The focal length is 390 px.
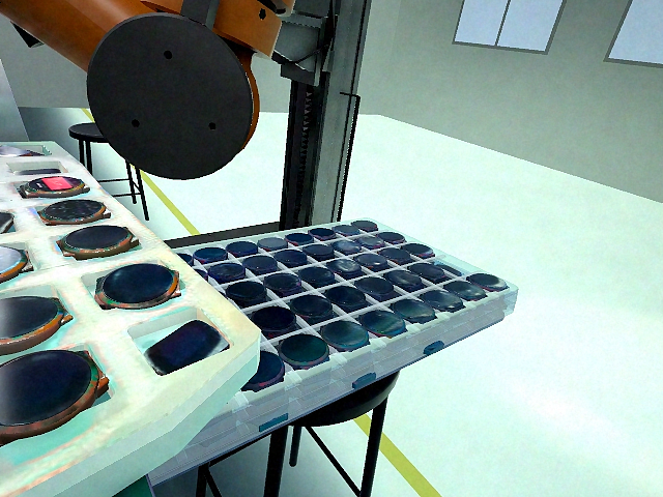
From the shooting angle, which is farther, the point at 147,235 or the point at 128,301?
the point at 147,235

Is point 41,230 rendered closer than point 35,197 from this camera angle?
Yes

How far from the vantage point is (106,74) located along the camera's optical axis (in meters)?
0.228

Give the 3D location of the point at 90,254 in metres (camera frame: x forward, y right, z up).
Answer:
(0.312, -0.195, -0.005)

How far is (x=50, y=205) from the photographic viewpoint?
0.375 metres

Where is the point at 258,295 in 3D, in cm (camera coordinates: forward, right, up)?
(50.0, -9.4, -6.1)

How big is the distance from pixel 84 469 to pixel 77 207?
28.1 cm

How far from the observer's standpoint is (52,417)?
0.182 metres

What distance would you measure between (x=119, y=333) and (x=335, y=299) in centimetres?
29.3

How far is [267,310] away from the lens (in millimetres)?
468

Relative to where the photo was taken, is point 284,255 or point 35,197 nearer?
point 35,197

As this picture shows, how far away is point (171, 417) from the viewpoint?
20.2cm

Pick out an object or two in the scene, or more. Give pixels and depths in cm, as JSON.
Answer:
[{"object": "black watch", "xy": [73, 243], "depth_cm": 31.8}, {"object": "blister tray", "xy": [241, 413], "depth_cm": 33.4}]

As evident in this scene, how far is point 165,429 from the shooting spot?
202mm

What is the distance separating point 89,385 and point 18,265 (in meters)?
0.143

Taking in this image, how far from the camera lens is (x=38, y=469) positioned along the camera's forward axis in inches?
6.54

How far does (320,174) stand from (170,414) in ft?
2.615

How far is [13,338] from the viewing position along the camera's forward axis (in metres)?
0.218
